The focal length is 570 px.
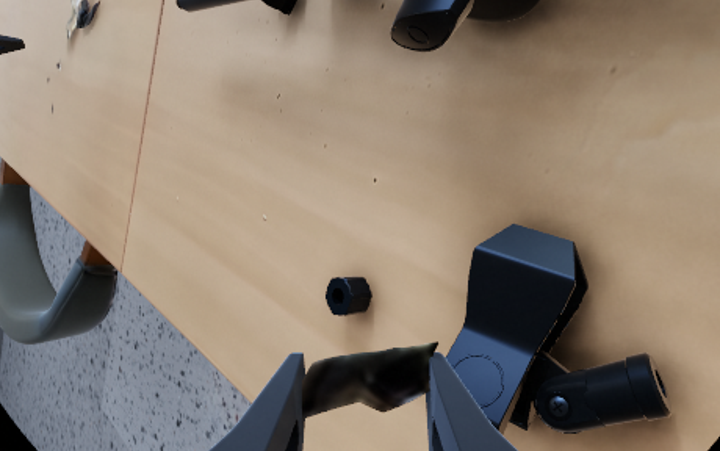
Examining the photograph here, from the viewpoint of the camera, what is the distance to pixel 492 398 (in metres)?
0.20

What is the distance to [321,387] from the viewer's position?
0.13 metres

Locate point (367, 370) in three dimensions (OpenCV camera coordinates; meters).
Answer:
(0.002, 0.033, 0.131)

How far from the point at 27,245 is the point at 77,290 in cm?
43.2

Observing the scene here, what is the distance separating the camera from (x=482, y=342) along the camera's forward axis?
21.6 cm

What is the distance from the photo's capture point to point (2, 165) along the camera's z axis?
1.15 meters

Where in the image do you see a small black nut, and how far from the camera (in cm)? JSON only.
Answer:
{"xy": [342, 292], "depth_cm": 31.3}

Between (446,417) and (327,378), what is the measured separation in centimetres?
3.4

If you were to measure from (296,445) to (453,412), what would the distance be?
3.8 cm

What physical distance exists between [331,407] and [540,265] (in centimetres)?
11.3

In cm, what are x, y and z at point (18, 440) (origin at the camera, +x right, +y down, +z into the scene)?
(-0.9, 0.6, 1.5)

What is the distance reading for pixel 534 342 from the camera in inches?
8.19

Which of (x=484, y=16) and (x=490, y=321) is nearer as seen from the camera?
(x=490, y=321)

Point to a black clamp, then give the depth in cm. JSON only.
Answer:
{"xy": [522, 379], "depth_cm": 20.3}

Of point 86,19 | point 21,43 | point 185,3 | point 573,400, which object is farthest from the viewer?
point 86,19

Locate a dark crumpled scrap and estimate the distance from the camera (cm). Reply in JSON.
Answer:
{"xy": [360, 381], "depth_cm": 13.0}

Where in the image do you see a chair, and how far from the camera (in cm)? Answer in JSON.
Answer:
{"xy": [91, 285], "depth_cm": 81.1}

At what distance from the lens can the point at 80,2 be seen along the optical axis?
638mm

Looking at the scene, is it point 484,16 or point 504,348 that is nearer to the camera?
point 504,348

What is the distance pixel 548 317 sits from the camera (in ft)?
0.68

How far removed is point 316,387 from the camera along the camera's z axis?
130 mm
